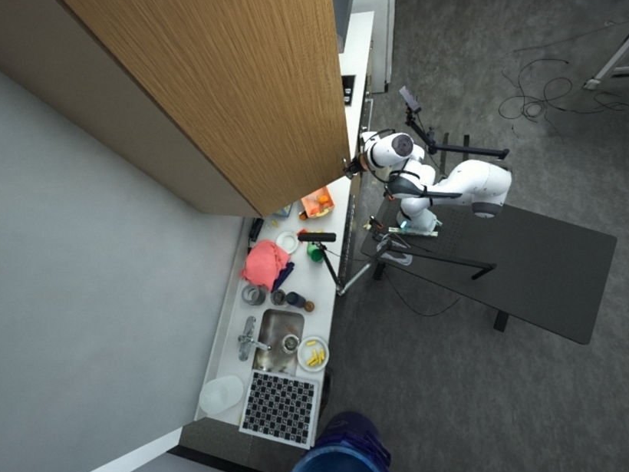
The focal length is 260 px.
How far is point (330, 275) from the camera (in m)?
1.582
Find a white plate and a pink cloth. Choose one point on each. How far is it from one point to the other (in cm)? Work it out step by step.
White plate: pixel (304, 352), depth ≈ 147.4 cm
Pink cloth: pixel (259, 262), depth ≈ 163.3 cm
Offset in the image plane ≈ 58.0 cm
Depth offset = 163.3 - 147.4 = 15.9 cm
Distance = √(offset in the image plane² + depth offset²) = √(58.0² + 15.9²) = 60.1 cm
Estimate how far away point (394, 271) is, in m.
2.371
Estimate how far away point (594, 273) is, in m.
1.345
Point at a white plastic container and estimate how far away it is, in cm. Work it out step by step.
Location: (211, 395)
Opposite edges: (199, 404), (242, 383)
Apparent size = √((242 - 199)² + (404 - 383)²) = 48 px
Actual size ≈ 24.1 cm
Depth = focal length × actual size / apparent size = 260 × 24.1 / 48 = 130.5 cm
